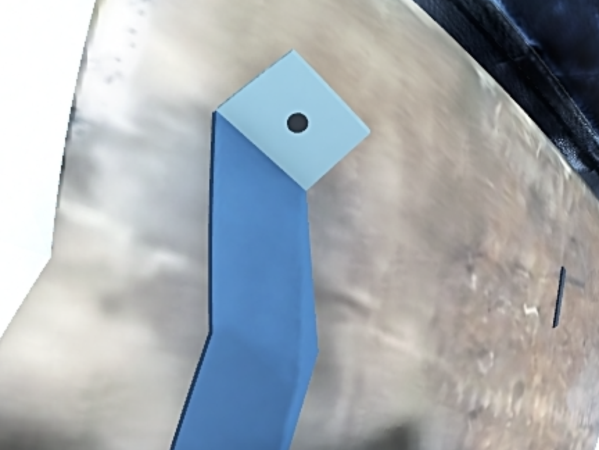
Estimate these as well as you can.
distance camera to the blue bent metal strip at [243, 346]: 12 centimeters
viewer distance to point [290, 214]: 13 centimeters
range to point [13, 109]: 9 centimeters
